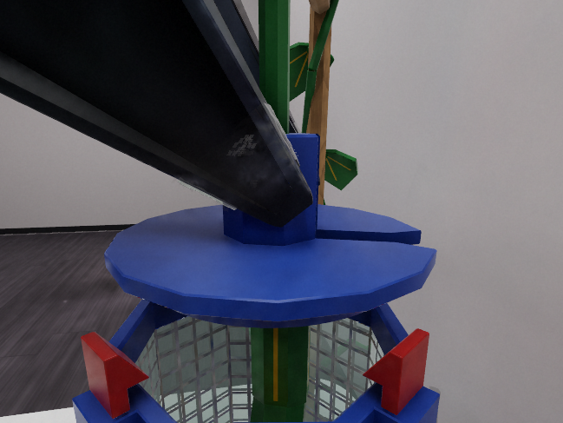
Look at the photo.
Q: the spot at pixel (198, 60) or the spot at pixel (552, 93) nearer to camera
A: The spot at pixel (198, 60).
Q: the spot at pixel (407, 175) or the cage lid at (180, 260) nearer to camera
A: The cage lid at (180, 260).
Q: the spot at pixel (110, 130) or the spot at pixel (545, 119) nearer to camera
A: The spot at pixel (110, 130).
